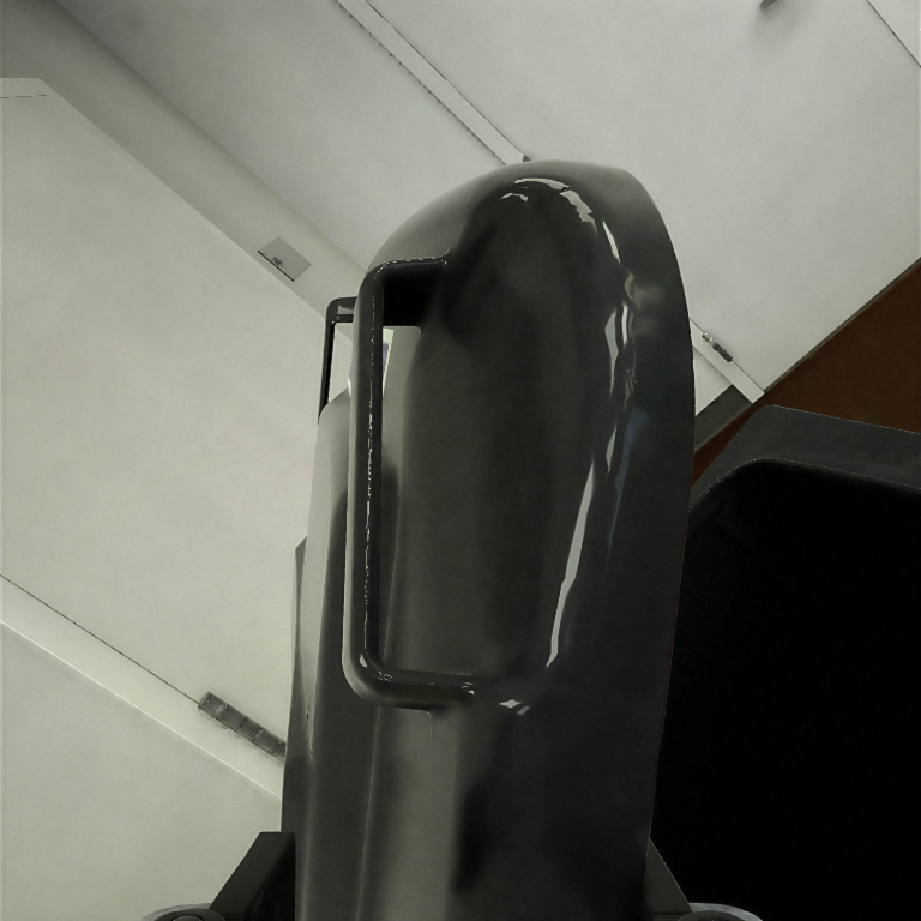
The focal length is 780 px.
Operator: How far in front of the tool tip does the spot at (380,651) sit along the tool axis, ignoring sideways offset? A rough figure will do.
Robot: Around 3 cm.
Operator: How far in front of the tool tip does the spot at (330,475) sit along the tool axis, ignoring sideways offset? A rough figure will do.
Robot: Around 8 cm.
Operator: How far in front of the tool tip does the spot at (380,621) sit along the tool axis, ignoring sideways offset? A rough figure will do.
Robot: Around 3 cm.
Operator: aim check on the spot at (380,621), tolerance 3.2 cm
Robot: No.
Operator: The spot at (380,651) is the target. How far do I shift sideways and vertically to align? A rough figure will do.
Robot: Left by 2 cm and up by 4 cm.
